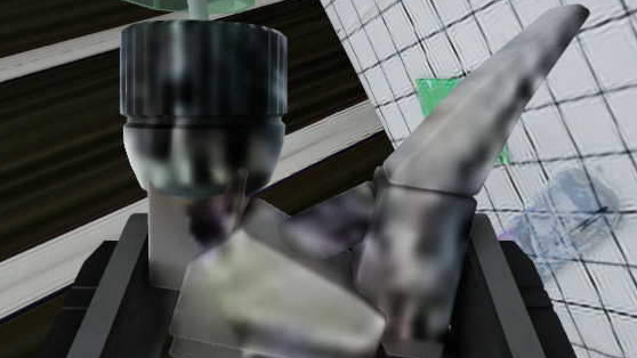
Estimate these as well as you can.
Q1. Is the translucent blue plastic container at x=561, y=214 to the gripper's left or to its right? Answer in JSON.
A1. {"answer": "right"}

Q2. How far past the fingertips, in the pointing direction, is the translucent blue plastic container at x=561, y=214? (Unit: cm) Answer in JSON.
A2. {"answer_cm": 20.1}

